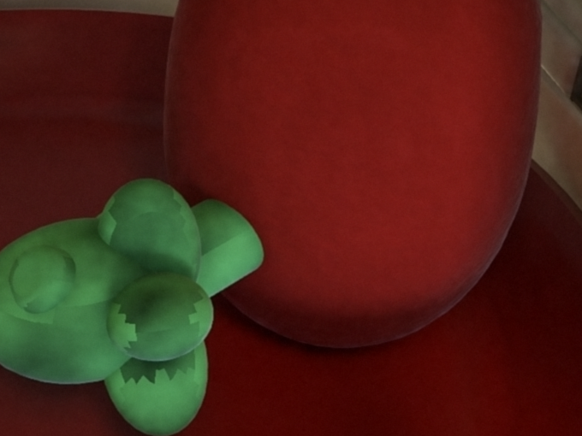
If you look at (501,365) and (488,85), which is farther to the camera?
(501,365)

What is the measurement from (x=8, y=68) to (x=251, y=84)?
13.7 cm

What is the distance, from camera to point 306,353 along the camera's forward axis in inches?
9.33

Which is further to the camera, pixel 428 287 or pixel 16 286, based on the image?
pixel 428 287

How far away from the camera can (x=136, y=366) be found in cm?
18.1

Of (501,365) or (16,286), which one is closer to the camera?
(16,286)

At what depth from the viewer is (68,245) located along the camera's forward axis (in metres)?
0.180

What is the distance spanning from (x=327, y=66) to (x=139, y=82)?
13.3 cm

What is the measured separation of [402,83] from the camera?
0.179 m

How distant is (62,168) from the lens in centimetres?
28.1

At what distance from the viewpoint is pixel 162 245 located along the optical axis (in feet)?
0.594

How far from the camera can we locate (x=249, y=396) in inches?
8.94

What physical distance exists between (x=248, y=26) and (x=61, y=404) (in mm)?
90

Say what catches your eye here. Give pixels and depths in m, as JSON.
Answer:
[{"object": "red ovoid", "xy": [383, 71], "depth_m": 0.178}]

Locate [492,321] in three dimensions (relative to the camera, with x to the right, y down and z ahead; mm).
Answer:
(45, 23, 244)

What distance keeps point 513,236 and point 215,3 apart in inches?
3.97

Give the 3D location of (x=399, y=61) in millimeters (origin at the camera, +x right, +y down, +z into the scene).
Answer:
(18, -25, 178)

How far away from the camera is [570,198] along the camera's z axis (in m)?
0.254
